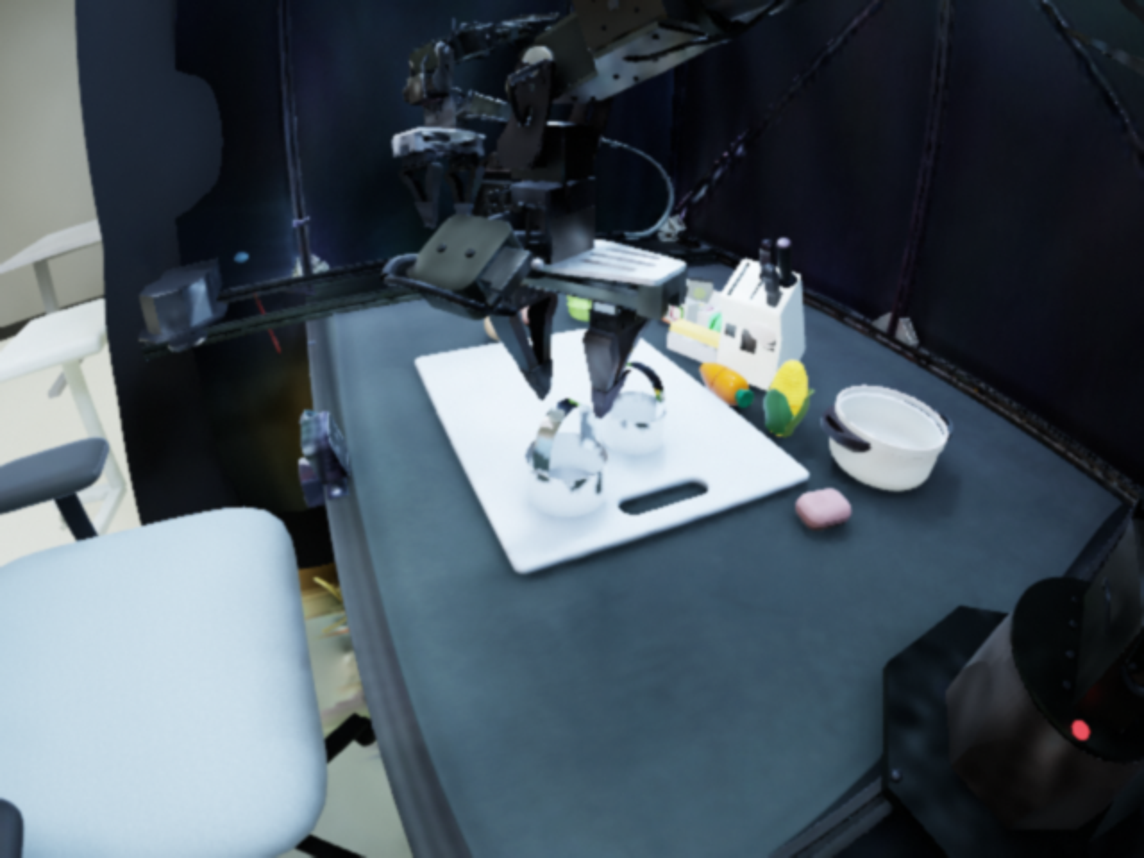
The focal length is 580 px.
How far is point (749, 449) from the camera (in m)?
0.514
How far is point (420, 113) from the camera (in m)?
0.911
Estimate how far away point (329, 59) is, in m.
0.762
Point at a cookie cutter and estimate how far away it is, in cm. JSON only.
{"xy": [537, 460], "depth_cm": 41.7}
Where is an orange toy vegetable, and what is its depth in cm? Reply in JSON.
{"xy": [714, 374], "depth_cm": 59.5}
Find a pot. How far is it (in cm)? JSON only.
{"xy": [866, 444], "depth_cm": 45.7}
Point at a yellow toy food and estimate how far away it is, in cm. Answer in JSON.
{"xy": [785, 395], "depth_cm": 52.0}
